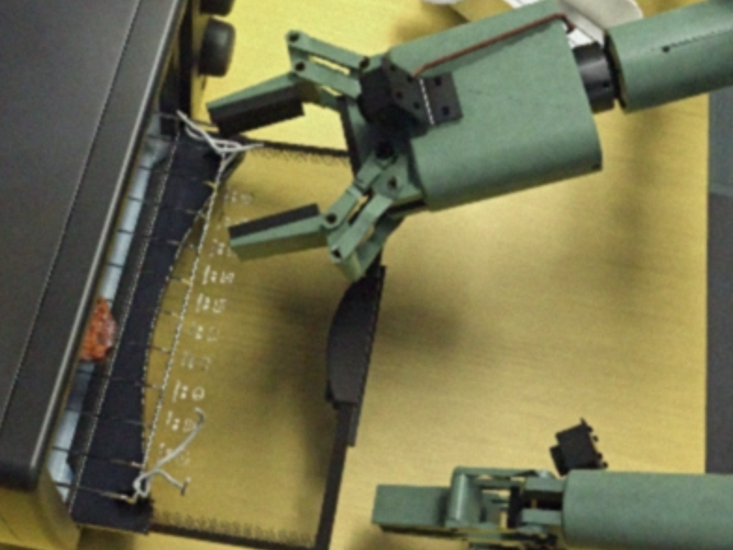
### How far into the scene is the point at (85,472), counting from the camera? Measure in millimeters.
599

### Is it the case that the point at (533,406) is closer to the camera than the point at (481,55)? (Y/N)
N

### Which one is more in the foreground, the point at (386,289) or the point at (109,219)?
point at (109,219)

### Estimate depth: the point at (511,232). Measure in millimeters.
741

